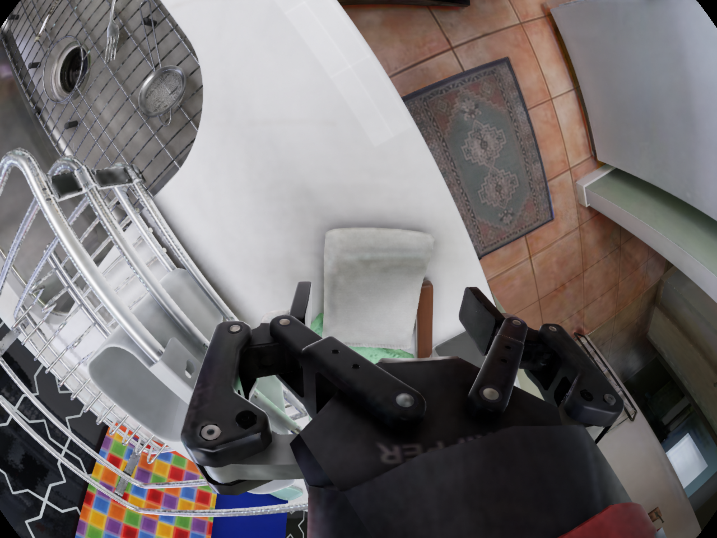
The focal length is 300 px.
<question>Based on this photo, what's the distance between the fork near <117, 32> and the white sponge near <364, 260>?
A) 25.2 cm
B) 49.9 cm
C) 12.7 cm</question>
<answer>B) 49.9 cm</answer>
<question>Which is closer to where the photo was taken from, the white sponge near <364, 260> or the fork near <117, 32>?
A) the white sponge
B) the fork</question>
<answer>A) the white sponge</answer>
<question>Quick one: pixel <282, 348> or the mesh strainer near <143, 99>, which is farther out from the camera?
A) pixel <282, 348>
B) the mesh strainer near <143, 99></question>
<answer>B) the mesh strainer near <143, 99></answer>
